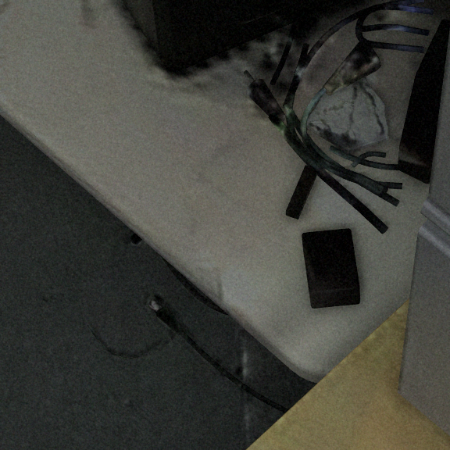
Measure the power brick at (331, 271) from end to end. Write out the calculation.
Physical size ≈ 6.8 cm
Endpoints: (326, 230), (336, 306)
Size in pixels = sqrt((336 - 326)^2 + (306 - 230)^2) = 77 px
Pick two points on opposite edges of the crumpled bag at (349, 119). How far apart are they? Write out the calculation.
Physical size ≈ 7.2 cm
Endpoints: (316, 133), (385, 105)
Size in pixels = sqrt((385 - 316)^2 + (133 - 105)^2) = 74 px
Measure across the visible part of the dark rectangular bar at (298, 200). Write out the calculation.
Physical size ≈ 5.0 cm
Endpoints: (291, 217), (311, 169)
Size in pixels = sqrt((311 - 291)^2 + (217 - 169)^2) = 52 px
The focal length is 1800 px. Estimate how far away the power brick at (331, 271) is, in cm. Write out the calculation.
Distance from the camera = focal length * physical size / size in pixels = 1800 * 6.8 / 77 = 159.0 cm
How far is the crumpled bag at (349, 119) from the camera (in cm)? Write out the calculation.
Distance from the camera = focal length * physical size / size in pixels = 1800 * 7.2 / 74 = 175.1 cm
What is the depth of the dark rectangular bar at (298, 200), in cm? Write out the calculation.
Distance from the camera = focal length * physical size / size in pixels = 1800 * 5.0 / 52 = 173.1 cm
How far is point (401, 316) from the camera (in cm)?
142.3
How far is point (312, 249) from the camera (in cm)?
160.3
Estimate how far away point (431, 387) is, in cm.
128.1
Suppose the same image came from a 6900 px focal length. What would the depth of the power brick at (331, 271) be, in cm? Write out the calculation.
Distance from the camera = focal length * physical size / size in pixels = 6900 * 6.8 / 77 = 609.4 cm
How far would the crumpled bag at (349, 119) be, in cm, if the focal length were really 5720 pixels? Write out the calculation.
Distance from the camera = focal length * physical size / size in pixels = 5720 * 7.2 / 74 = 556.5 cm
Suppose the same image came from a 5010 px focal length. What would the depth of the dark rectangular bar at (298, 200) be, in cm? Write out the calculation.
Distance from the camera = focal length * physical size / size in pixels = 5010 * 5.0 / 52 = 481.7 cm
